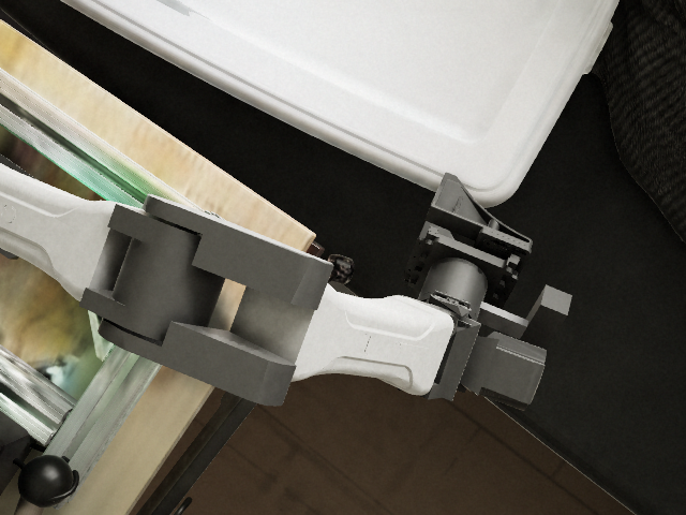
Taking depth into account, the spot at (465,41) and the spot at (219,433) are 47 centimetres apart.
Between the spot at (219,433) and the spot at (331,202), the one more in the foreground is the spot at (219,433).
The direct distance between the spot at (262,274) and the spot at (331,202) works out to 57 centimetres.
The estimated distance from the spot at (370,168) to the spot at (684,292) is 40 centimetres.
